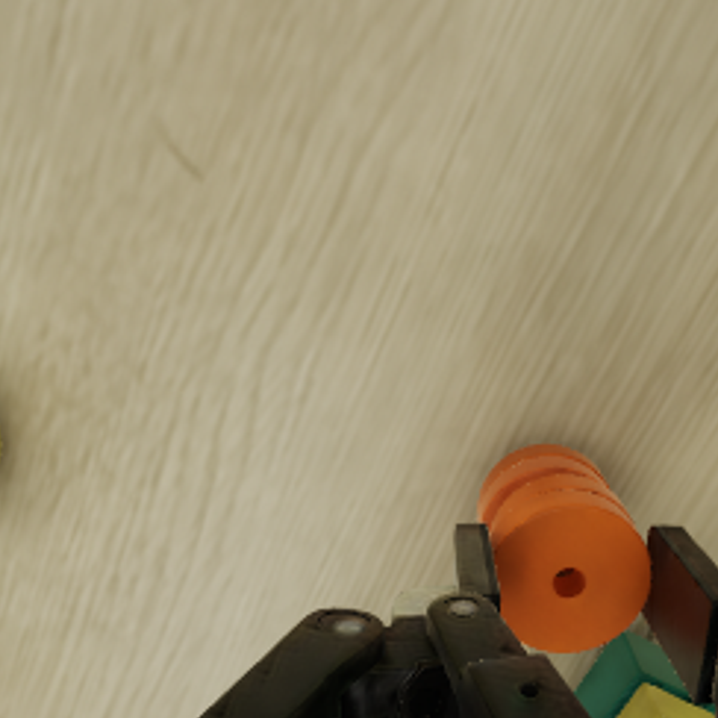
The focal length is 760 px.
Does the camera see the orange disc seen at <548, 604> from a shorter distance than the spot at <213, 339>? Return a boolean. true
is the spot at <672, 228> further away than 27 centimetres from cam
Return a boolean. false
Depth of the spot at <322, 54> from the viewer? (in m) 0.191 metres
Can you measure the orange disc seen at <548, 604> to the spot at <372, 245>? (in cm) 9.7 centimetres
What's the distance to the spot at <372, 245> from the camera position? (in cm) 19.7 centimetres
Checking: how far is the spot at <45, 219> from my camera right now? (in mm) 204 millimetres
